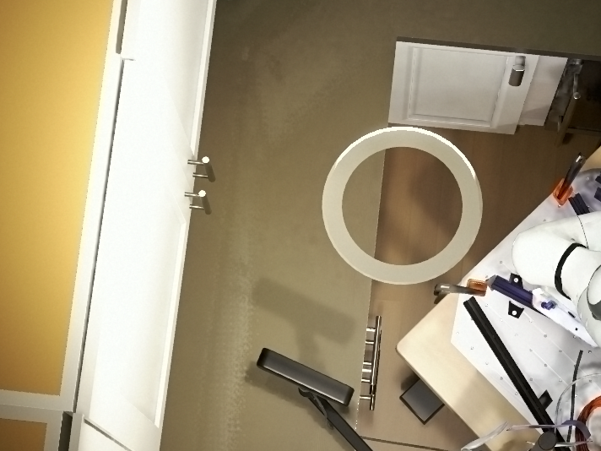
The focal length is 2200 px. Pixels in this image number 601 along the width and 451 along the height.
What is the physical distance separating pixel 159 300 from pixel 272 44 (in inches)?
35.32

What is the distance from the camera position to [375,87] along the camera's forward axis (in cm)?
414.1

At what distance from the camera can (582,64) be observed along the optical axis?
4332 millimetres

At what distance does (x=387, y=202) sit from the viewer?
5.031 metres

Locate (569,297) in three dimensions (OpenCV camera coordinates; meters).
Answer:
(0.468, 0.126, 3.833)

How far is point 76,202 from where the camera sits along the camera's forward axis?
273.3cm

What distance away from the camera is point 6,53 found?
9.081ft

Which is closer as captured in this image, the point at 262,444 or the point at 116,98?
the point at 116,98

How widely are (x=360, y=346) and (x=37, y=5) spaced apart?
144.5 cm

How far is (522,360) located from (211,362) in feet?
2.013

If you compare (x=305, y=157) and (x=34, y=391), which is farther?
(x=305, y=157)

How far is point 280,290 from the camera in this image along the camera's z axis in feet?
13.388

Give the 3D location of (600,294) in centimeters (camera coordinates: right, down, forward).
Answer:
(48.2, 11.0, 353.8)

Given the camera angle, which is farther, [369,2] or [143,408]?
[369,2]

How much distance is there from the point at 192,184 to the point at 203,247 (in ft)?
1.561

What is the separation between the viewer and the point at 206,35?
11.976 ft

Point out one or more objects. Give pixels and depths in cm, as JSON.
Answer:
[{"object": "cabinet door", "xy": [128, 399], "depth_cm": 314.6}, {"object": "drawer", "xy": [376, 329], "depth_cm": 417.7}]

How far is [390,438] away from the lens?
4.940 meters
